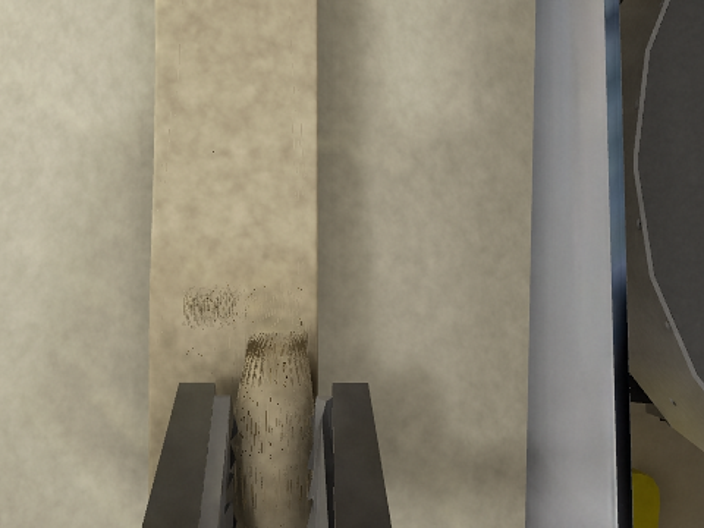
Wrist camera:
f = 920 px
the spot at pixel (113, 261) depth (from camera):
17 centimetres
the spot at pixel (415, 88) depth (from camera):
17 centimetres
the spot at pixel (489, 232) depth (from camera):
17 centimetres
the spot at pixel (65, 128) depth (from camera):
17 centimetres
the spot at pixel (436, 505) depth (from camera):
17 centimetres
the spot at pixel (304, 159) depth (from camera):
13 centimetres
